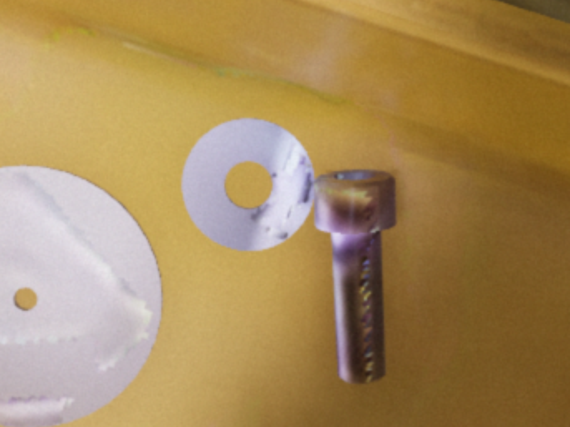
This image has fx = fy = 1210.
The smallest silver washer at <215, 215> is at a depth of 15 centimetres.
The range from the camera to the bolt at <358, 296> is 15 centimetres.
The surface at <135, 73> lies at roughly 15 centimetres from the camera.
